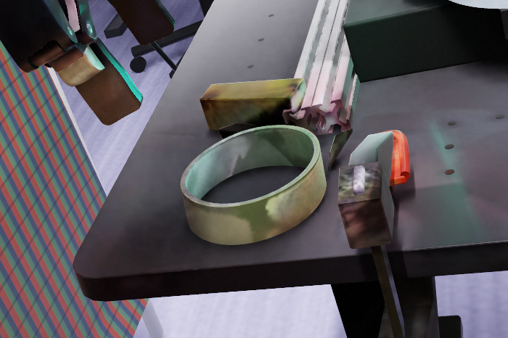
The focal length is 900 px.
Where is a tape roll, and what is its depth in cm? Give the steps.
Pixel: (237, 226)
Edge pixels: (183, 200), (324, 170)
Size in pixels = √((324 − 183)² + (200 − 170)²) = 144 px
True size ≈ 7.9 cm
Distance from the camera = focal length × true size ÷ size in pixels = 900 × 7.9 ÷ 144 = 49.4 cm
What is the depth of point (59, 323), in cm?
141.4
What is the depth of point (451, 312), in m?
1.603
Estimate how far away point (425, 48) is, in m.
0.578
